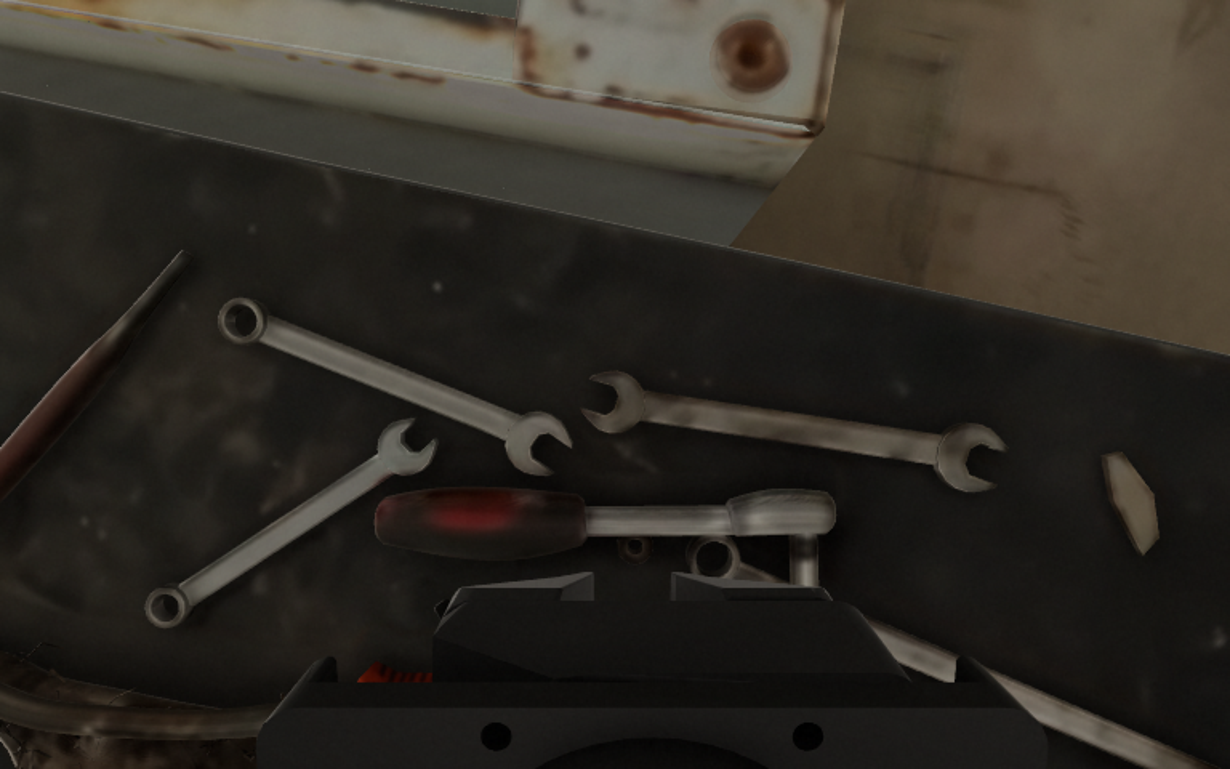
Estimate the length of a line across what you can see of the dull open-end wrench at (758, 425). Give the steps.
Real size ≈ 11.5 cm
Opposite edges: (615, 405), (967, 456)
Apparent size = √((967 - 615)² + (456 - 405)²) = 356 px
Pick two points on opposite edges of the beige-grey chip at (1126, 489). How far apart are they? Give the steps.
Real size ≈ 3.2 cm
Opposite edges: (1107, 453), (1154, 541)
Apparent size = √((1154 - 1107)² + (541 - 453)²) = 100 px
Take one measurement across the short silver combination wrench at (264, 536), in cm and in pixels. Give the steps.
Real size ≈ 10.0 cm
Opposite edges: (145, 612), (408, 446)
Apparent size = √((408 - 145)² + (612 - 446)²) = 311 px
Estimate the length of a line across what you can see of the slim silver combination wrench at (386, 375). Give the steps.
Real size ≈ 11.0 cm
Opposite edges: (226, 304), (534, 441)
Apparent size = √((534 - 226)² + (441 - 304)²) = 337 px
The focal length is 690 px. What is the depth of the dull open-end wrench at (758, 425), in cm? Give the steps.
Distance = focal length · real size / apparent size = 690 · 11.5 / 356 = 22.3 cm
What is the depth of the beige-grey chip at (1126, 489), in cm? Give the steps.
Distance = focal length · real size / apparent size = 690 · 3.2 / 100 = 22.1 cm
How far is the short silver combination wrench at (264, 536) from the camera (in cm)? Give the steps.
Distance = focal length · real size / apparent size = 690 · 10.0 / 311 = 22.2 cm
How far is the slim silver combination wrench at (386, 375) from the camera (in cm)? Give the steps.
Distance = focal length · real size / apparent size = 690 · 11.0 / 337 = 22.5 cm
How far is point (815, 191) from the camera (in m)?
1.027
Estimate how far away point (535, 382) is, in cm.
22.8
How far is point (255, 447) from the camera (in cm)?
22.9
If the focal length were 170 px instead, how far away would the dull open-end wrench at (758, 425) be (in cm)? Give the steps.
Distance = focal length · real size / apparent size = 170 · 11.5 / 356 = 5.5 cm
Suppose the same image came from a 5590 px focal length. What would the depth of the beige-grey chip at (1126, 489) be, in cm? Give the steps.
Distance = focal length · real size / apparent size = 5590 · 3.2 / 100 = 178.9 cm
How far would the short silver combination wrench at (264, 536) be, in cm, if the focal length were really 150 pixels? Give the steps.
Distance = focal length · real size / apparent size = 150 · 10.0 / 311 = 4.8 cm
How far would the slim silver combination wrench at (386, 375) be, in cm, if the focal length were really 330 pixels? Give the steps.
Distance = focal length · real size / apparent size = 330 · 11.0 / 337 = 10.8 cm
